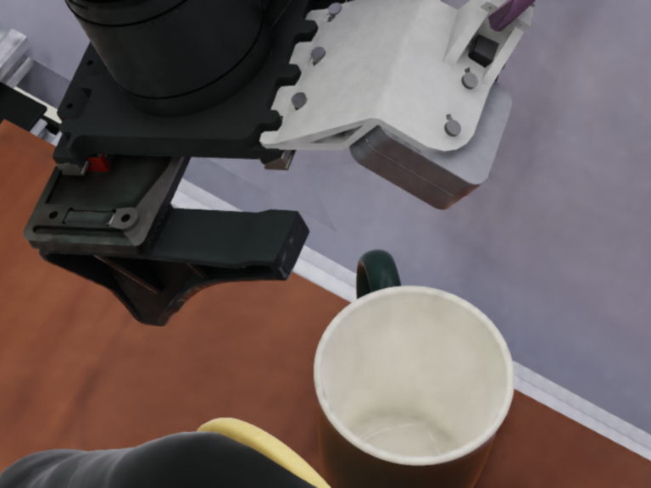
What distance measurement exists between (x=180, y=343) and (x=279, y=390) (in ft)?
0.179

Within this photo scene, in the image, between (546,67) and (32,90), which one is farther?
(32,90)

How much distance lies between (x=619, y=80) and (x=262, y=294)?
0.250 meters

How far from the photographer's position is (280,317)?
3.397 feet

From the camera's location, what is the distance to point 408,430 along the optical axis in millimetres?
997

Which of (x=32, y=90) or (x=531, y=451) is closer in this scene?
(x=531, y=451)

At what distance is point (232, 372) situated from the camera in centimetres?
101.8

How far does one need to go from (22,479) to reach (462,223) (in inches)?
14.29

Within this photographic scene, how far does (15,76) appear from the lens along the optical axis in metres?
1.124

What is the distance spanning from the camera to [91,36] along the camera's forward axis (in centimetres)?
69.2

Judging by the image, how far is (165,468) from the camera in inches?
21.25

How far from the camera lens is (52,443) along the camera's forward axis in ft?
3.261

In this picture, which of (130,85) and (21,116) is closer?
(130,85)

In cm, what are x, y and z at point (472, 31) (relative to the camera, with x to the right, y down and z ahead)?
(4.8, -6.9, 67.8)

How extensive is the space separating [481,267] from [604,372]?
8.3 centimetres

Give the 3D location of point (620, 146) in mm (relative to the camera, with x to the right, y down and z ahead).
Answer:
(127, -42, 901)

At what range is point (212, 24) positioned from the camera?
0.684 metres

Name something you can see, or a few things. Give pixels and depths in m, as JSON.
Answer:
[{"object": "dark green cup", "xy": [381, 424], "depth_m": 0.997}]
